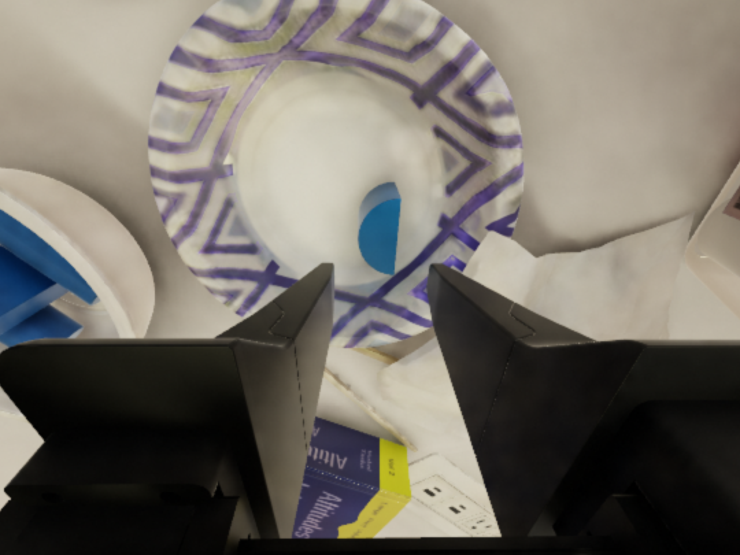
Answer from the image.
The distance between the camera and the wooden chopstick at pixel (329, 374) comes out to 0.227 m.
The straight-line distance between the wooden chopstick at pixel (329, 374) and the half-round blue block at pixel (381, 240) is 0.122 m.
Out of the spot at (622, 313) and the half-round blue block at pixel (381, 240), the one further from the camera is the spot at (622, 313).
